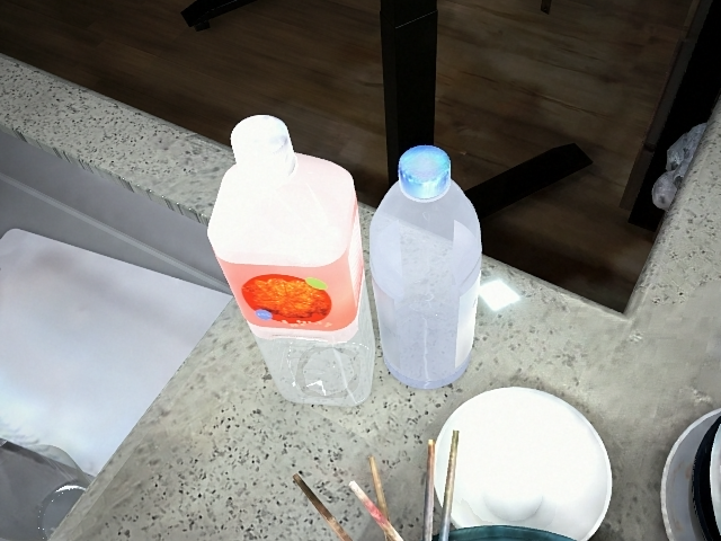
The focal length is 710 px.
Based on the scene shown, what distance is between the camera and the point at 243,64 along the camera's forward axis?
85.47 inches

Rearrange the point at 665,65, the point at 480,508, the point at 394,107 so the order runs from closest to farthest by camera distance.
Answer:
the point at 480,508 → the point at 394,107 → the point at 665,65

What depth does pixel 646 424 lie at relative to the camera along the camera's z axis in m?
0.590

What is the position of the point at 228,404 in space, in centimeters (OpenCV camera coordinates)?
(-11.8, 11.9, 63.2)

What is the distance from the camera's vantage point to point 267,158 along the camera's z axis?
378 mm

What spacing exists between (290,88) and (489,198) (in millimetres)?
752

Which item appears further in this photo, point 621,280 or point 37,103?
point 621,280

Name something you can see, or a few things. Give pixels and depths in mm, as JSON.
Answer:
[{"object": "clear water bottle", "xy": [425, 347], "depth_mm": 551}, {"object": "chopstick", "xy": [447, 514], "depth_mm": 446}, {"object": "plastic bottle", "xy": [312, 281], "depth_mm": 440}]

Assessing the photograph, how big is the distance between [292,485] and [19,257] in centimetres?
55.3

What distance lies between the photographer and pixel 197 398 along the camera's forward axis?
63.8cm

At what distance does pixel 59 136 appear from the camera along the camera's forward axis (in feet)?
2.741

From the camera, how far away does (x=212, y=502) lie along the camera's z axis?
23.06 inches

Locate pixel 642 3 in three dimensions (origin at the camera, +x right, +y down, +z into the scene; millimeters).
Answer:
(864, -816, 2167)

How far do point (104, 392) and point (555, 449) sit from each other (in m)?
0.514

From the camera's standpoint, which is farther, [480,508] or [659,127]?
[659,127]

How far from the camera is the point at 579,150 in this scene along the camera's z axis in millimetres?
1778

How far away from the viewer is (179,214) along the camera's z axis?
2.587 ft

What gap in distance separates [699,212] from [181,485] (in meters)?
0.551
